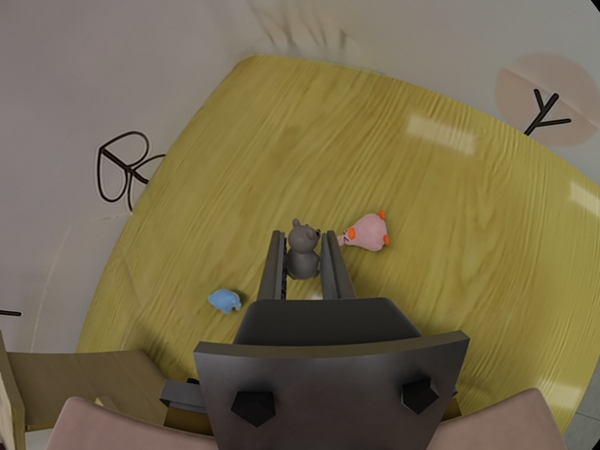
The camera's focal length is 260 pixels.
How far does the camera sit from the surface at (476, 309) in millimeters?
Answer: around 158 mm
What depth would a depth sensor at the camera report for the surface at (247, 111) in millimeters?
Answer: around 267 mm
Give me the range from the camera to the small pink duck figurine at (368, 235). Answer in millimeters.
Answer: around 173 mm
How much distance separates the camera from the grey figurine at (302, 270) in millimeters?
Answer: around 126 mm
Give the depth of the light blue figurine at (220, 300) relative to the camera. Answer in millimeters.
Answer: around 179 mm
